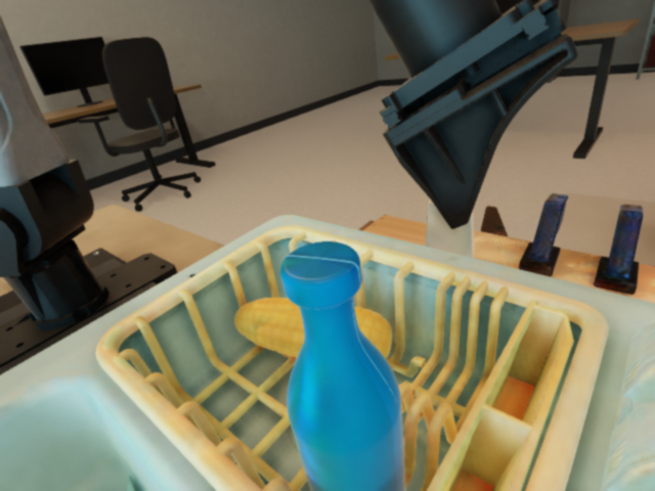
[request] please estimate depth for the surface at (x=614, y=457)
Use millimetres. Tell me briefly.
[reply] Approximately 98 mm.
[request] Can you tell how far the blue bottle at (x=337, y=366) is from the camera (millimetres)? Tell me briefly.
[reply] Looks like 85 mm.
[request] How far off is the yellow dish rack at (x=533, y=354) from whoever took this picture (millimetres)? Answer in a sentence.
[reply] It's about 155 mm away.
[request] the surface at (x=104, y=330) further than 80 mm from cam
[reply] Yes
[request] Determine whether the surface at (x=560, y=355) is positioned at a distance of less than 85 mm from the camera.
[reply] No
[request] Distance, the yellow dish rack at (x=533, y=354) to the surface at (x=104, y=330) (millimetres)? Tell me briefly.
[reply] approx 201 mm
